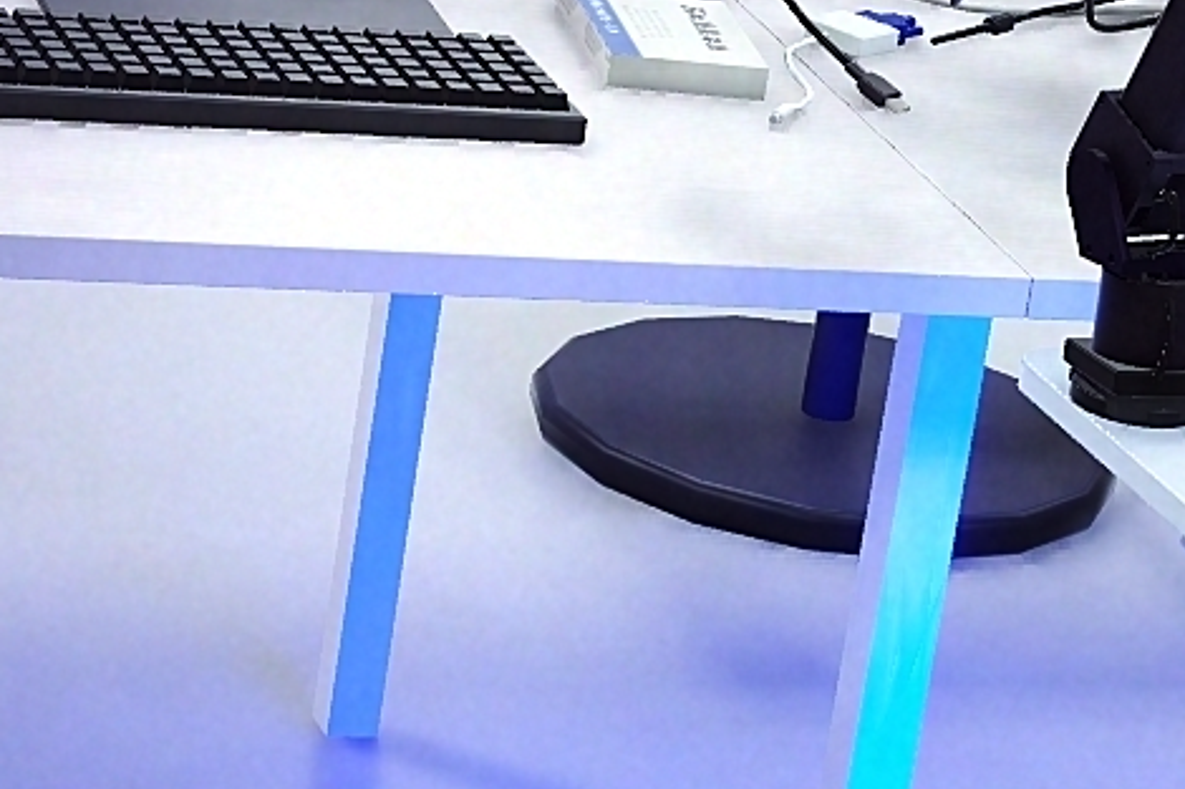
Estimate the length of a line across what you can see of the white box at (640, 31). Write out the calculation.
Actual size ≈ 11.7 cm
Edge pixels: (569, 25), (753, 43)
Size in pixels = √((753 - 569)² + (43 - 25)²) = 185 px
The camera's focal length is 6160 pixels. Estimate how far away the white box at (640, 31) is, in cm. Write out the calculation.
Depth = focal length × actual size / size in pixels = 6160 × 11.7 / 185 = 389.6 cm
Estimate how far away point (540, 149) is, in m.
3.537
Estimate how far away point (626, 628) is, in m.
4.922
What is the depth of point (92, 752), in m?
4.507
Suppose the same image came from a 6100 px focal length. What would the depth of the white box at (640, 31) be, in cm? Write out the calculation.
Depth = focal length × actual size / size in pixels = 6100 × 11.7 / 185 = 385.8 cm
